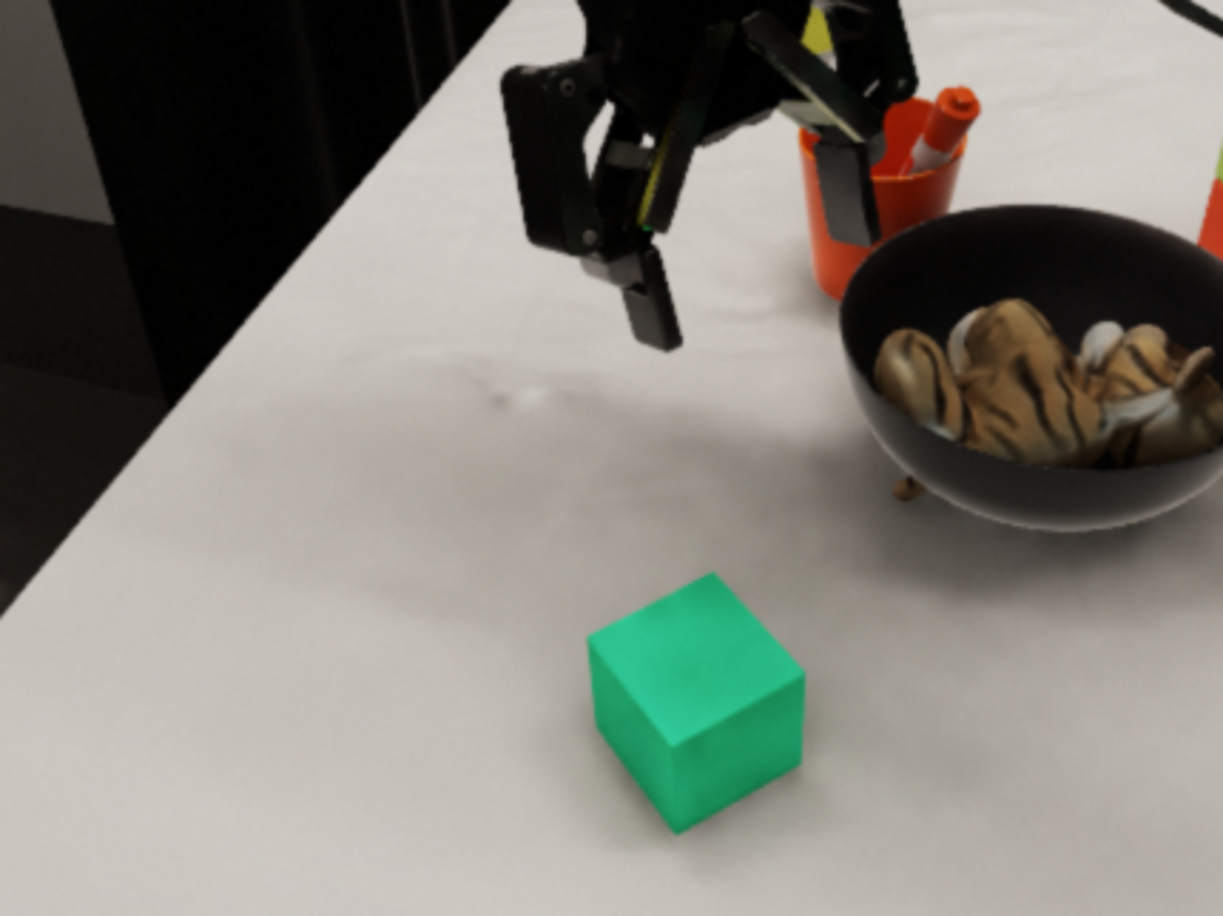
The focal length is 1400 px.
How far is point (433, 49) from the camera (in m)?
1.617
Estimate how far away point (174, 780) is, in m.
0.517
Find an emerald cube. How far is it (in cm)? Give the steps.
Location: (692, 650)
Edges: (647, 606), (753, 791)
Span in the image = √((753 - 647)² + (791 - 606)²) = 213 px
True span ≈ 7.3 cm
Distance from the camera = focal length · true span / span in the image = 1400 · 7.3 / 213 = 48.0 cm
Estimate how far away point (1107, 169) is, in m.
0.758
